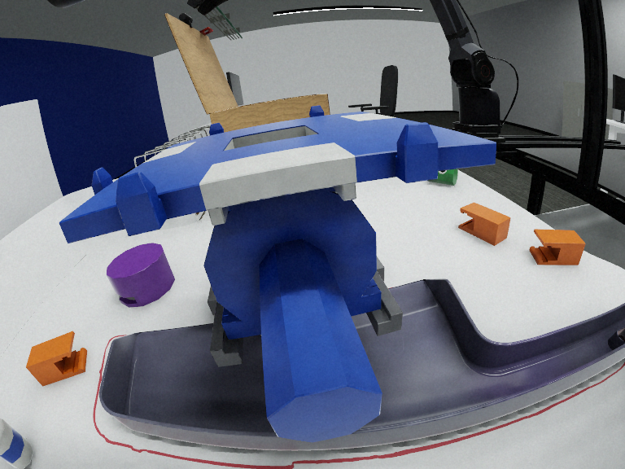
Of the two, the blue mechanical apparatus @ <251, 186> and the cap @ <135, 271>, which is closest to the camera? -> The blue mechanical apparatus
Give me the range from the camera to the clip @ <562, 250>. Measure in cm. Round it. Write numbers in words. -> Eighteen centimetres
Can you estimate how far the point at <432, 256> is from the point at <43, 374>? Measure in cm. Round it. Write numbers in words. -> Thirty-two centimetres
How far apart, point to point, are the blue mechanical apparatus @ <251, 186> and the cap @ <135, 271>? Measure in cm. Round it. Write numbers in words. -> Twenty centimetres
depth of the point at <43, 374>
Measure in cm. Round it. Write numbers in words. -> Thirteen centimetres
Is it the point at <432, 256> or the point at <488, 409> that's closer to the camera? -> The point at <488, 409>
What's the depth to the point at <465, 291>? Measure in cm. Round it. Write numbers in words. -> Nineteen centimetres
What's the range from the camera to the point at <369, 301>? Measure in cm. Round it. Write numbers in words. -> Twelve centimetres
